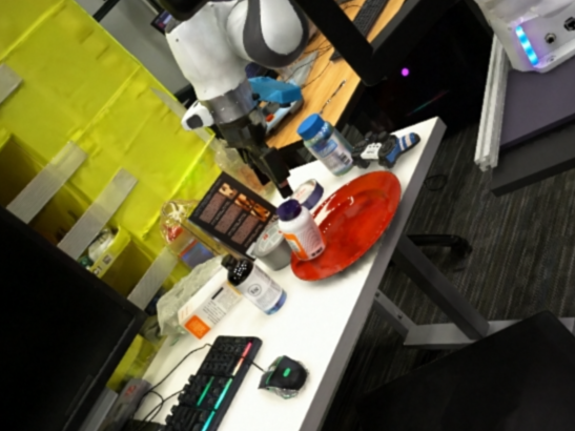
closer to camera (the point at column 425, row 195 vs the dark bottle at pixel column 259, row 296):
The dark bottle at pixel column 259, row 296
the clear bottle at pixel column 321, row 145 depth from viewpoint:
1.29 m
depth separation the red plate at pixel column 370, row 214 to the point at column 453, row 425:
0.37 m
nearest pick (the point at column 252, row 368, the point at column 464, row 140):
The point at column 252, row 368
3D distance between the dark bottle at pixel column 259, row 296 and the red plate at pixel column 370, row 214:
0.25 m
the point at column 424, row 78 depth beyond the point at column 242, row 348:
1.42 m
